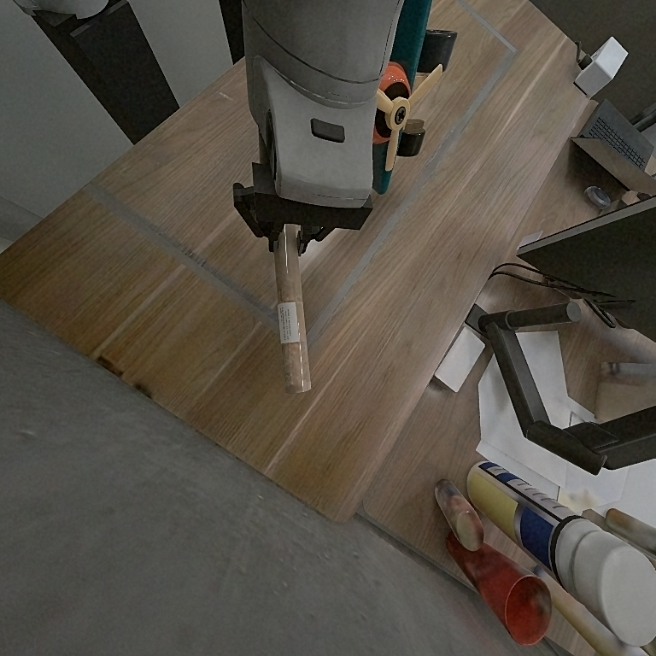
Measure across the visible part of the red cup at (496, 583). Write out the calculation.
Physical size ≈ 8.7 cm
Endpoints: (480, 596), (521, 565)
Size in the image = √((521 - 480)² + (596 - 565)²) = 51 px
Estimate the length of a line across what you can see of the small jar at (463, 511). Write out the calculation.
Physical size ≈ 5.1 cm
Endpoints: (447, 521), (472, 507)
Size in the image = √((472 - 447)² + (521 - 507)²) = 29 px
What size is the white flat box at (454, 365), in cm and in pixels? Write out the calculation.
Physical size ≈ 13.8 cm
Endpoints: (442, 387), (473, 334)
Size in the image = √((473 - 442)² + (387 - 334)²) = 61 px
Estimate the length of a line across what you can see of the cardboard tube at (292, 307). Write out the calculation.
Physical size ≈ 3.6 cm
Endpoints: (278, 309), (303, 307)
Size in the image = √((303 - 278)² + (309 - 307)²) = 25 px
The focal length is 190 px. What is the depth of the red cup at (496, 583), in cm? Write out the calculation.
Depth = focal length · physical size / size in the image = 190 · 8.7 / 51 = 32.4 cm
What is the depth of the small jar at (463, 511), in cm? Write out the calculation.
Depth = focal length · physical size / size in the image = 190 · 5.1 / 29 = 33.4 cm
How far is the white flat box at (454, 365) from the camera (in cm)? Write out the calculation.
Depth = focal length · physical size / size in the image = 190 · 13.8 / 61 = 43.0 cm
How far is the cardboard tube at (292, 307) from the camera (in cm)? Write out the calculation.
Depth = focal length · physical size / size in the image = 190 · 3.6 / 25 = 27.4 cm
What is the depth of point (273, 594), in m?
0.201
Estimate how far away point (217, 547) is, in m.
0.205
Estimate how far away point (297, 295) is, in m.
0.288
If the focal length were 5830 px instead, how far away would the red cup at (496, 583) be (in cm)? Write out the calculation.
Depth = focal length · physical size / size in the image = 5830 · 8.7 / 51 = 994.5 cm
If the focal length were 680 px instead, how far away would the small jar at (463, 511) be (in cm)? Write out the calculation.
Depth = focal length · physical size / size in the image = 680 · 5.1 / 29 = 119.6 cm
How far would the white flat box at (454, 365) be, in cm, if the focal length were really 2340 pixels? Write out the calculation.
Depth = focal length · physical size / size in the image = 2340 · 13.8 / 61 = 529.4 cm
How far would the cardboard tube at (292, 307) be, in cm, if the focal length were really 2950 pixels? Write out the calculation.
Depth = focal length · physical size / size in the image = 2950 · 3.6 / 25 = 424.8 cm
